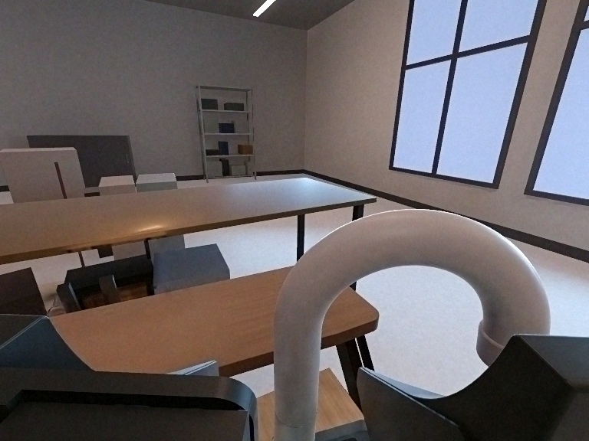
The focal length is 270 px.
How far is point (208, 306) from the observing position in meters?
0.311

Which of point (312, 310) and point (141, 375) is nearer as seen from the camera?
point (141, 375)

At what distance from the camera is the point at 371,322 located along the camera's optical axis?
290 millimetres

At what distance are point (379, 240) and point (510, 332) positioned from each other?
0.054 metres

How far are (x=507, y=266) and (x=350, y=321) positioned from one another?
23.3 centimetres

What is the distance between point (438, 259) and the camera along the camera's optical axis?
0.259 ft

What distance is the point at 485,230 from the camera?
0.259 ft

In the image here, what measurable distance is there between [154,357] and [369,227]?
0.813 feet

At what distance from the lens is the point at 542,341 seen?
0.046m

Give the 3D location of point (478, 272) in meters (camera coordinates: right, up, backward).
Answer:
(0.054, -0.015, -0.079)

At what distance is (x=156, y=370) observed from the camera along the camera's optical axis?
0.228 m

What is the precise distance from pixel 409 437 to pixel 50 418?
93 millimetres

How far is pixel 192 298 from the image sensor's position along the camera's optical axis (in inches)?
12.82

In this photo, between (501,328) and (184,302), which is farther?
(184,302)

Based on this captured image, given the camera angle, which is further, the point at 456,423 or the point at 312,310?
the point at 312,310

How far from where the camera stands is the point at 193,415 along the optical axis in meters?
0.033

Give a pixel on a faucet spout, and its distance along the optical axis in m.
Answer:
[299,329], 0.089 m

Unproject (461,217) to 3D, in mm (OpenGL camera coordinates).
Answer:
(50, 1, -81)
